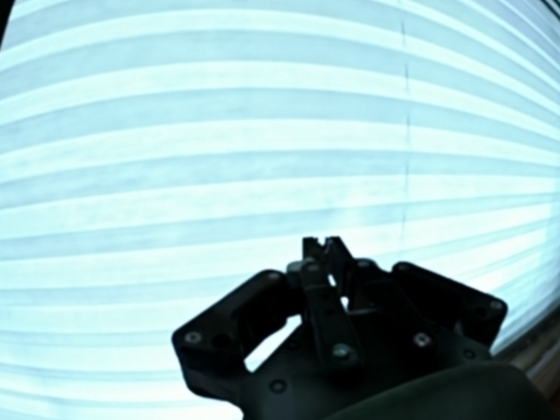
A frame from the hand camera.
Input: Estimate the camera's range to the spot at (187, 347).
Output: 75 millimeters
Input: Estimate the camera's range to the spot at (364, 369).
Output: 68 millimeters
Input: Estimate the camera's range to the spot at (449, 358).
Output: 67 millimeters
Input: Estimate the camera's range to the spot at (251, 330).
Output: 102 millimeters
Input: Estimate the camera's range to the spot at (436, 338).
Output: 68 millimeters
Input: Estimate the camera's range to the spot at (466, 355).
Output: 67 millimeters
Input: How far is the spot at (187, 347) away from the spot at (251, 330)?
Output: 32 millimeters
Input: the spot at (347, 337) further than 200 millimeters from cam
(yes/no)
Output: no
